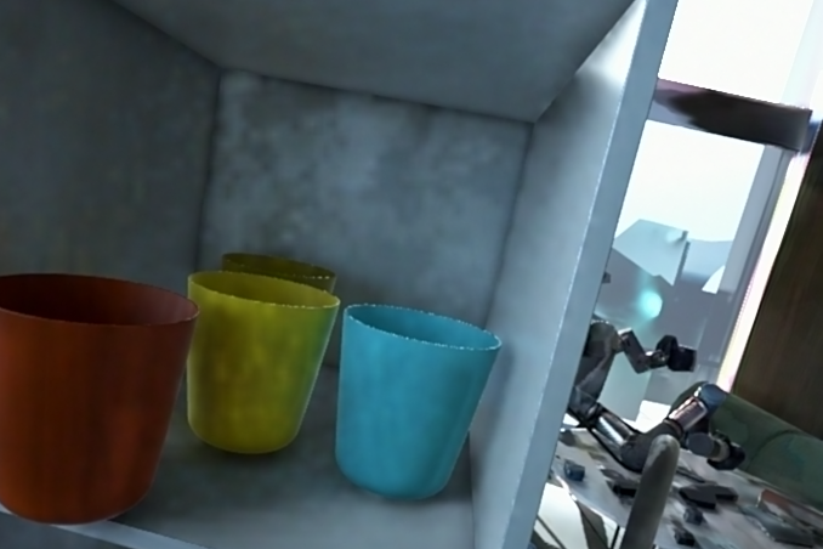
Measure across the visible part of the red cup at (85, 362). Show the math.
Real size ≈ 10.3 cm
Opposite edges: (85, 275), (85, 524)
Size in the image = 524 - 275 = 249 px
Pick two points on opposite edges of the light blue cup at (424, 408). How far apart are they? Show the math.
Real size ≈ 6.5 cm
Opposite edges: (338, 391), (473, 418)
Size in the image = √((473 - 338)² + (418 - 391)²) = 138 px
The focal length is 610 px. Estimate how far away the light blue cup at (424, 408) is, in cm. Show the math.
Distance from the camera = focal length · real size / size in the image = 610 · 6.5 / 138 = 28.7 cm
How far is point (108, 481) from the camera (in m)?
0.219
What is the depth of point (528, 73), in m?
0.300
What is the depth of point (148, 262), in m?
0.418
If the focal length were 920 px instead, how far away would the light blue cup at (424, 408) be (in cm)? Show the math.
Distance from the camera = focal length · real size / size in the image = 920 · 6.5 / 138 = 43.3 cm
